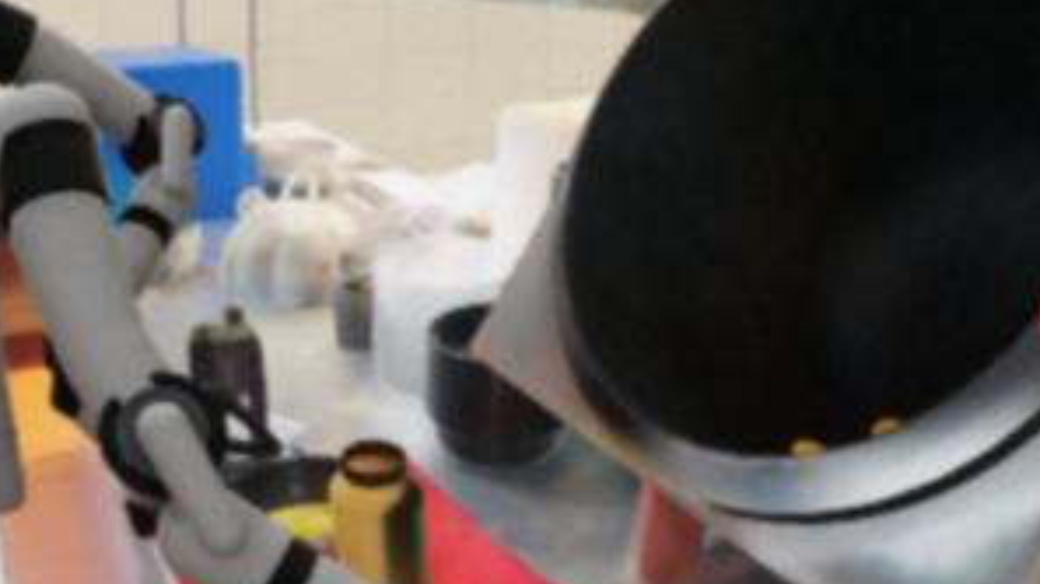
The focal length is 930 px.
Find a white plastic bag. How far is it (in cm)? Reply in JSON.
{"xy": [292, 267], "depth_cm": 156.2}
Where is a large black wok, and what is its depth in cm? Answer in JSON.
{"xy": [898, 96], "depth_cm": 70.6}
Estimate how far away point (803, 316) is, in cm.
76.3
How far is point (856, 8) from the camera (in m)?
0.641
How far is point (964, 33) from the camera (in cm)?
62.3
